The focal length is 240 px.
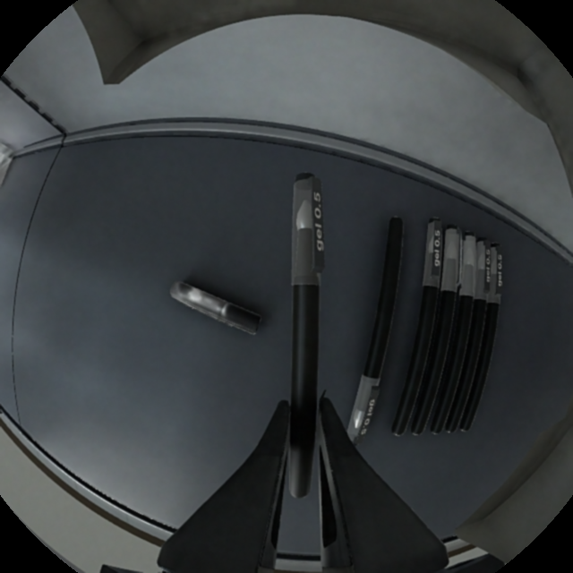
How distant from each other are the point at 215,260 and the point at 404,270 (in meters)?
0.120

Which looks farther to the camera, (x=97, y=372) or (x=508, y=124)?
(x=97, y=372)

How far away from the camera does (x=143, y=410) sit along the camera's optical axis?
0.447 feet

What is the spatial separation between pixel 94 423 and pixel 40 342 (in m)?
0.092

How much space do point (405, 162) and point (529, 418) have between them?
0.918ft

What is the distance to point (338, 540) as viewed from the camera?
0.033 m

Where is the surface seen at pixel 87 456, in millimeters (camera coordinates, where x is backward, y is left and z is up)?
(-131, 182, -155)

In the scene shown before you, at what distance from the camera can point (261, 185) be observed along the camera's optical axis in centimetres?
14.9

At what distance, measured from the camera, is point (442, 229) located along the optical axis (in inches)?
5.80

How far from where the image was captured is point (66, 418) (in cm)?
13.3

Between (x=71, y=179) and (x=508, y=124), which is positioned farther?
(x=71, y=179)

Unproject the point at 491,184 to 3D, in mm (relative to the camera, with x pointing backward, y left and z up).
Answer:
(-139, -170, 84)

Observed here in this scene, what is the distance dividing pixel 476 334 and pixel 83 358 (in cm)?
29.1

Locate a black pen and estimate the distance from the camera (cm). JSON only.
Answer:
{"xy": [300, 481], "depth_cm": 8.2}

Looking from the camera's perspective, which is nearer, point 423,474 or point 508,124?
point 508,124

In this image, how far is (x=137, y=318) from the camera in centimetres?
14.2

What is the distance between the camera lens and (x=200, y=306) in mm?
132

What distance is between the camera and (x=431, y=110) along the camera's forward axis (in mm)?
101
